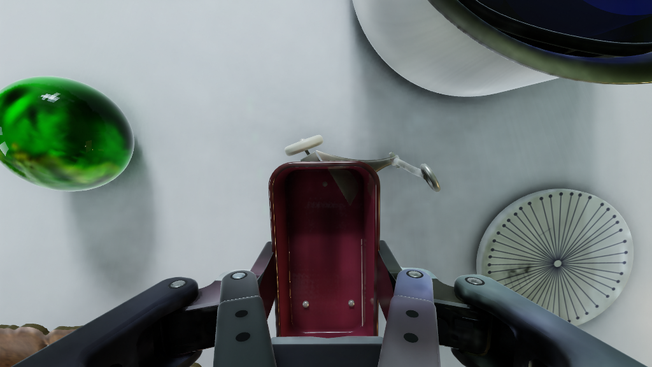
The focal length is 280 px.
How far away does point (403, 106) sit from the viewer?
0.613ft

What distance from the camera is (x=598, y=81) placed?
82mm

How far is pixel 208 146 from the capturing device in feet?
0.632

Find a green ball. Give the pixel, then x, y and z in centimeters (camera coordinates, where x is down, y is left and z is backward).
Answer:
(90, 139), at (-2.4, 12.8, -15.2)

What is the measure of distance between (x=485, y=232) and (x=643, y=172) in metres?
0.113

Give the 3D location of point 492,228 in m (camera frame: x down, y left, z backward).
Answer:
(0.031, -0.114, -0.191)

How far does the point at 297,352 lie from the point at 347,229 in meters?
0.082

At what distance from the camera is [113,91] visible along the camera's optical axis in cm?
18.8

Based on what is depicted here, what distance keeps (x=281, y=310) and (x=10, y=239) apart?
0.730 feet

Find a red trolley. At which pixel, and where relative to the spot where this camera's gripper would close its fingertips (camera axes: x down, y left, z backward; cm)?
[319,249], offset (-0.5, 0.3, 0.1)

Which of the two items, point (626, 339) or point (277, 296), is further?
point (626, 339)

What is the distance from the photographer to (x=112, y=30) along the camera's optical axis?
18.2 cm

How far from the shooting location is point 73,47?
0.603 ft

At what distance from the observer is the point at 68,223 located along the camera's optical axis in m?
0.203

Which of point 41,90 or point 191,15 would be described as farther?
point 191,15

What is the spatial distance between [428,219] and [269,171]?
0.117 metres

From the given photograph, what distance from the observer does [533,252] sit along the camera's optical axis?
192 mm

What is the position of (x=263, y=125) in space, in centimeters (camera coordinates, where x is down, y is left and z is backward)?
(-3.9, 4.2, -19.0)

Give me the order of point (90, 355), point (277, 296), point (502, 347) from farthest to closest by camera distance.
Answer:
point (277, 296)
point (502, 347)
point (90, 355)
